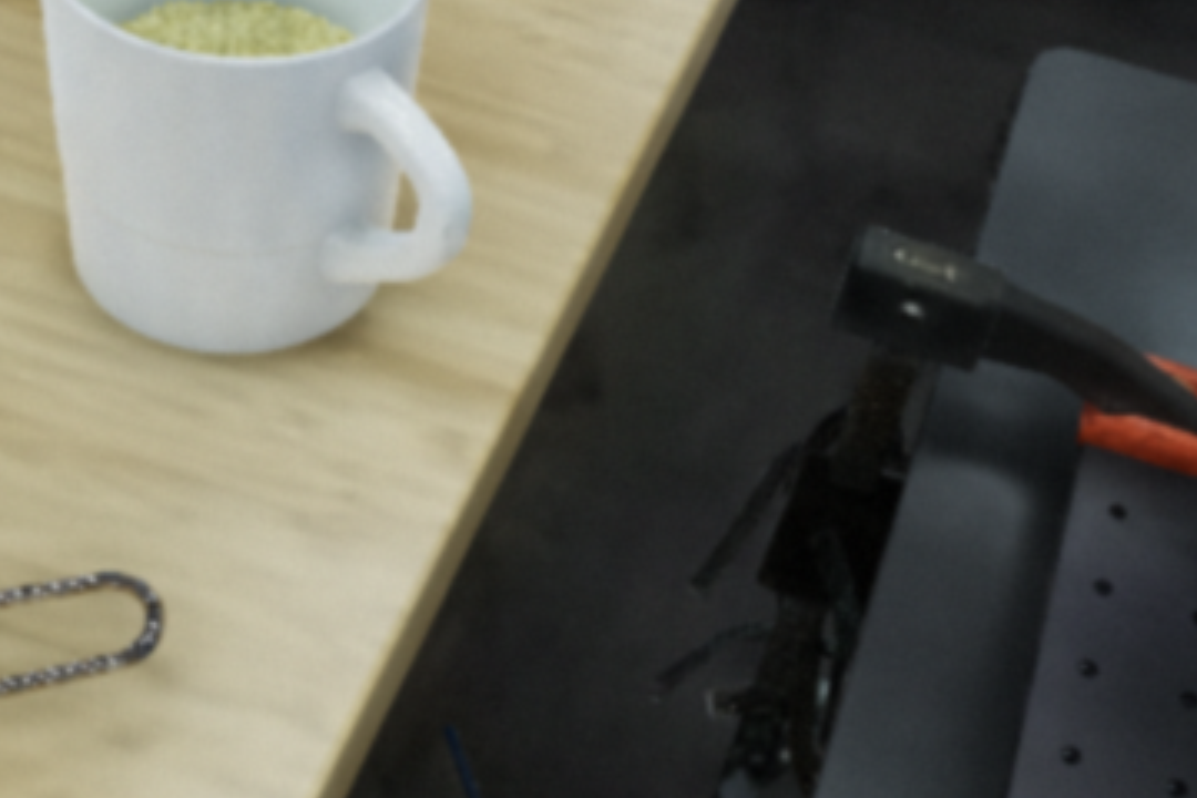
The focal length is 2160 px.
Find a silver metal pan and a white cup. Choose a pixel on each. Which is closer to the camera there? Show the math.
Silver metal pan: at (108, 666), depth ~ 36.0 cm
White cup: at (244, 234), depth ~ 41.6 cm
Depths: 36.0 < 41.6
Closer to the camera: silver metal pan
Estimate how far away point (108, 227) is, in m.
0.42
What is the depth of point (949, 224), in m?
1.65
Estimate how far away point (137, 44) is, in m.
0.38
